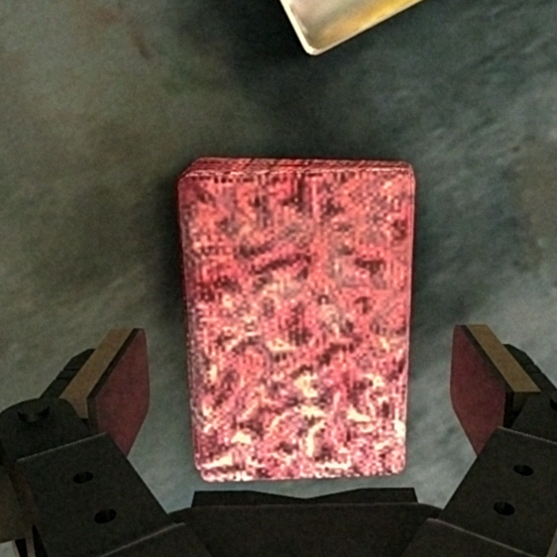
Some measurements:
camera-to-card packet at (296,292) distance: 16.4 centimetres
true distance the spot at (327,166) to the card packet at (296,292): 3.4 centimetres
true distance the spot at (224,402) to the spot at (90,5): 10.9 centimetres
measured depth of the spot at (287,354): 16.9 centimetres
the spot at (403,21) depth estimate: 15.4 centimetres
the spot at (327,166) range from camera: 16.1 centimetres
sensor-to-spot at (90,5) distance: 15.5 centimetres
